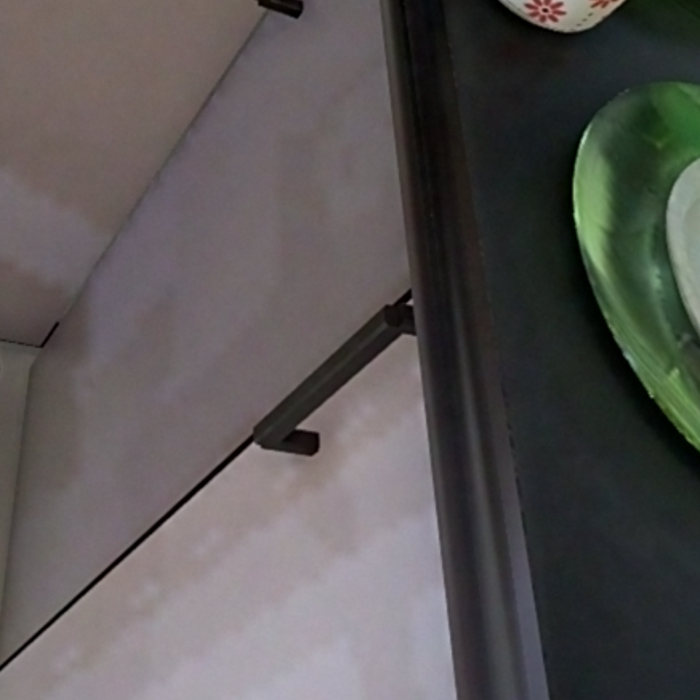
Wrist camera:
So how far away from us is pixel (426, 609) in this picture?
Somewhere near 461 millimetres.
What's the distance to pixel (434, 620) from the camera position?
About 455 millimetres.
How far off is pixel (382, 582) from whoever took this picture?
Somewhere near 495 millimetres.
depth check: pixel (40, 87) vs pixel (37, 414), which is farther
My answer is pixel (37, 414).
So how far is pixel (37, 414) from pixel (7, 287)?
130 millimetres
Quick one: depth of pixel (7, 287)?
About 1061 millimetres.
Give me the depth of pixel (268, 217).
It's 690 millimetres away.
